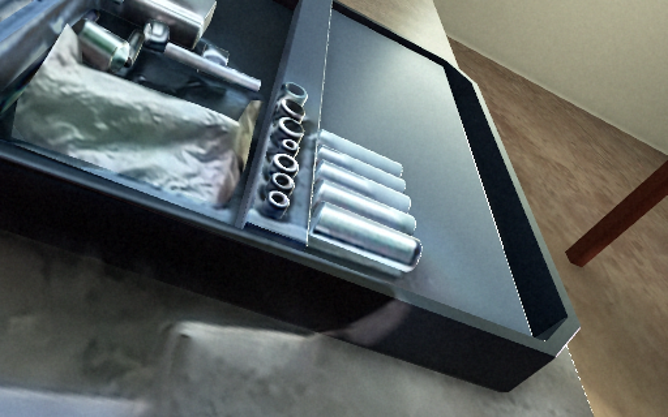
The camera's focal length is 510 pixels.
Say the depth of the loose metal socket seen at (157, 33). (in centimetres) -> 38.8 centimetres
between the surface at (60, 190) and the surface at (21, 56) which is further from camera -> the surface at (21, 56)
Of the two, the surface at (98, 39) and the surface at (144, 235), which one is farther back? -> the surface at (98, 39)
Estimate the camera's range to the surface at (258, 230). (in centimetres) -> 25.6 centimetres
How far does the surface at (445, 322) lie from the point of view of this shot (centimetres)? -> 28.3 centimetres
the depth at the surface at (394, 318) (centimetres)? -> 28.2 centimetres
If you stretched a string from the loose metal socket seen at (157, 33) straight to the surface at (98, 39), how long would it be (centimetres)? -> 6.4 centimetres
